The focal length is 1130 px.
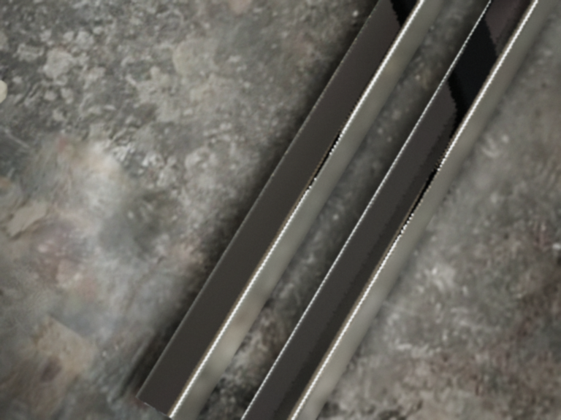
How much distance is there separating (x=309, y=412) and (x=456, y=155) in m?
0.13

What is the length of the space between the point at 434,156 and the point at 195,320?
0.13 meters

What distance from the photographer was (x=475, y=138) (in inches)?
19.85

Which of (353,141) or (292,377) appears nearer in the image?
(292,377)

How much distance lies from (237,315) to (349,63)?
0.422 ft

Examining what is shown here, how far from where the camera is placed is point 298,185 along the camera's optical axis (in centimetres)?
50.4

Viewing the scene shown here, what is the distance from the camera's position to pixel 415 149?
19.37 inches

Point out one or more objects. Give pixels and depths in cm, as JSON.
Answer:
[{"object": "metal bar", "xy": [367, 281], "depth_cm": 47.3}]

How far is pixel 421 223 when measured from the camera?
48.9cm

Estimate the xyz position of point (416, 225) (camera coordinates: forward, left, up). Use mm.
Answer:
(486, -59, -7)

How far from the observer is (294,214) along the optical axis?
50.0cm

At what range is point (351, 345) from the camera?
0.48 metres

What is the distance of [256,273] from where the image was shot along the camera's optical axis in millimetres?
492

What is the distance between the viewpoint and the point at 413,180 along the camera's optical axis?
0.49 meters

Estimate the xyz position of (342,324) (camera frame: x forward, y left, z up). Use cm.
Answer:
(46.8, -2.6, -4.7)

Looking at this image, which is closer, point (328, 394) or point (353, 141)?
point (328, 394)

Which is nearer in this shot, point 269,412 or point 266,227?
point 269,412
